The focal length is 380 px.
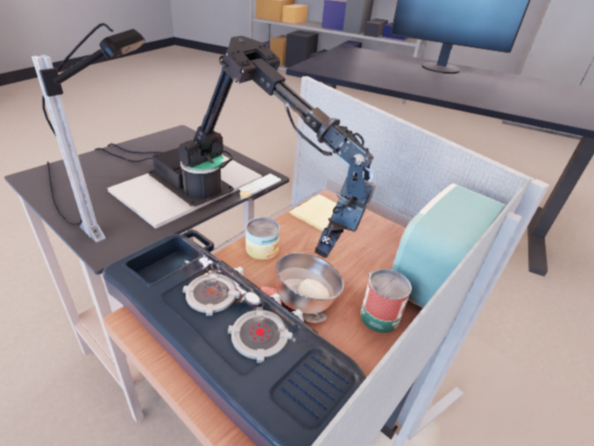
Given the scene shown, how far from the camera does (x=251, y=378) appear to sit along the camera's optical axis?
49.2 cm

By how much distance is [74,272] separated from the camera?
1.640m

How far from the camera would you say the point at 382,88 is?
1.708 m

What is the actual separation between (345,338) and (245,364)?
0.176 m

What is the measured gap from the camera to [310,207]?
893 mm

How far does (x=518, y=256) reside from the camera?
1996 mm

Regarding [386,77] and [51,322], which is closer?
[51,322]

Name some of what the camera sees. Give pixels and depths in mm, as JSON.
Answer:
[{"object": "red tomato sauce can", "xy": [380, 322], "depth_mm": 610}, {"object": "toy stove", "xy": [219, 343], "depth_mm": 534}, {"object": "silver metal bowl", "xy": [323, 273], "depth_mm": 691}]

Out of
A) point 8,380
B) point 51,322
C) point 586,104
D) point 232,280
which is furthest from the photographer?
point 586,104

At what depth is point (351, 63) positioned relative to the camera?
80.11 inches

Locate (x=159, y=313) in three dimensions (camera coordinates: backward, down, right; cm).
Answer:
(-56.3, 13.4, -20.5)

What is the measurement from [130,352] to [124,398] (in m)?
0.823

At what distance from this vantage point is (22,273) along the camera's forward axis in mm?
1610

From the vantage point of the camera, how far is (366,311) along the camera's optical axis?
622mm

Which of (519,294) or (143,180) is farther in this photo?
(519,294)

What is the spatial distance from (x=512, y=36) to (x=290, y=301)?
1914mm

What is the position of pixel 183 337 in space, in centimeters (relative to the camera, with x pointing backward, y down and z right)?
(-53.2, 16.1, -16.0)

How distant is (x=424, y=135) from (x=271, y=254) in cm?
41.7
